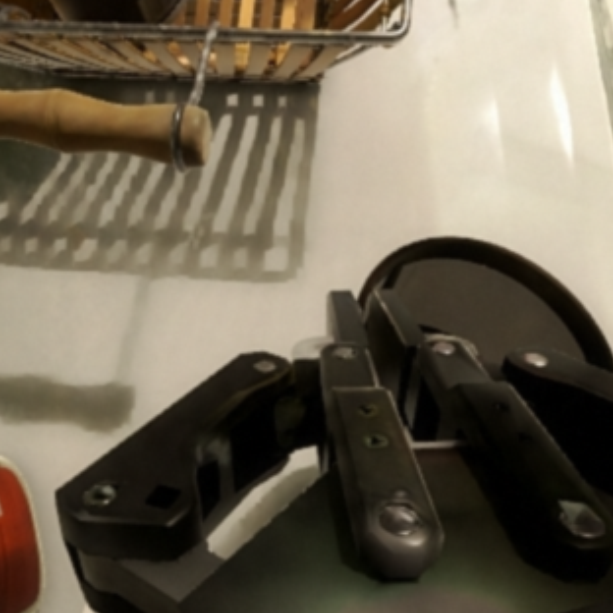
### I'm trying to figure out if the surface at (334,576) or the surface at (120,114) is closer to the camera. Which?
Going with the surface at (334,576).

### How far back from the lens is the surface at (69,307)?
It's about 31.8 cm away.

### How far does the surface at (334,134) sit from the surface at (403,568)?
Close to 30.5 cm.

### Is the surface at (403,568) or the surface at (334,134) the nearer one?
Should be the surface at (403,568).

### What's the camera depth reading for the surface at (484,148)?
Looks like 34.1 cm.

### What depth would a depth sensor at the camera report for the surface at (230,317)?
31.4 cm, roughly.

